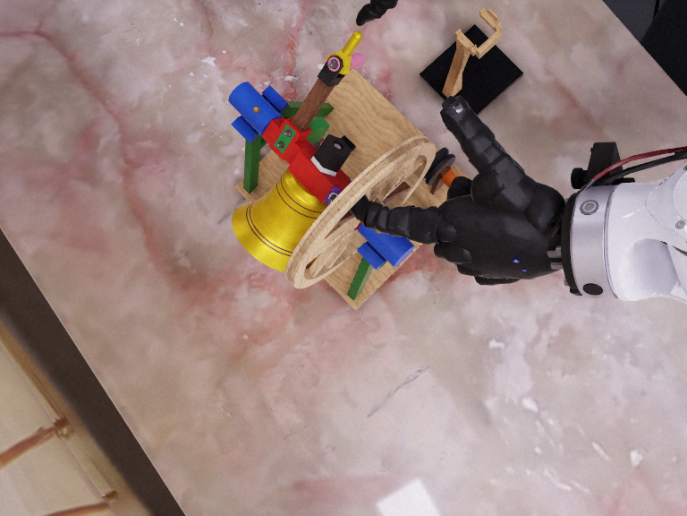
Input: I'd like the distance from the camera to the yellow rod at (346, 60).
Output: 0.654 m
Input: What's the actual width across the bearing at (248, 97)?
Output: 0.046 m
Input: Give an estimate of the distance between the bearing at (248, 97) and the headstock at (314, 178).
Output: 0.099 m
